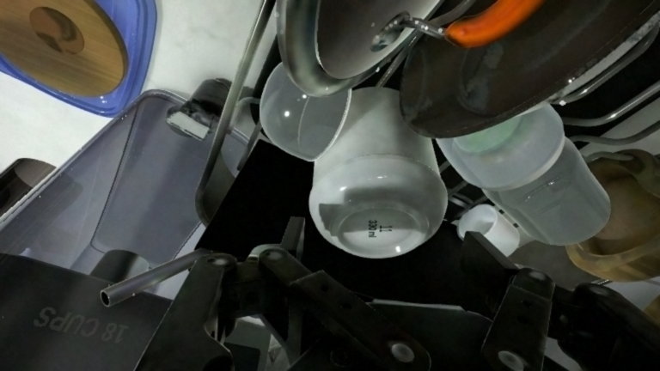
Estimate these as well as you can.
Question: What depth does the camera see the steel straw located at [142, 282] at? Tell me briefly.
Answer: Around 128 mm.

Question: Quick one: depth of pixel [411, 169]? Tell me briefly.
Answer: Somewhere near 149 mm.

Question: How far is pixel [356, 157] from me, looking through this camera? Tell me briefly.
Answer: The depth is 153 mm.

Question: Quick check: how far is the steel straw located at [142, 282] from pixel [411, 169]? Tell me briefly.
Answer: Estimated: 135 mm.

